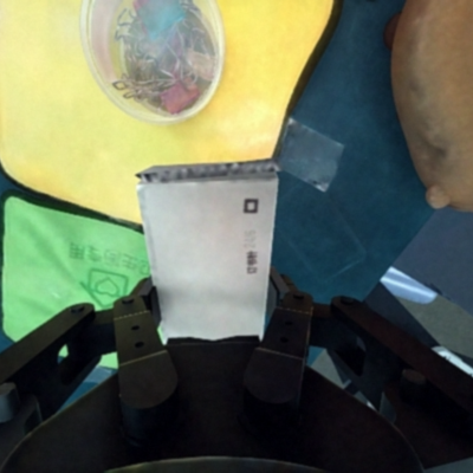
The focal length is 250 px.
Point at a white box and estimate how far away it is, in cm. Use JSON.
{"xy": [201, 293], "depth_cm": 12.6}
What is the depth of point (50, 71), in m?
0.23
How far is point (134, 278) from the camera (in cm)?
34.3
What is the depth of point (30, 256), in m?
0.32
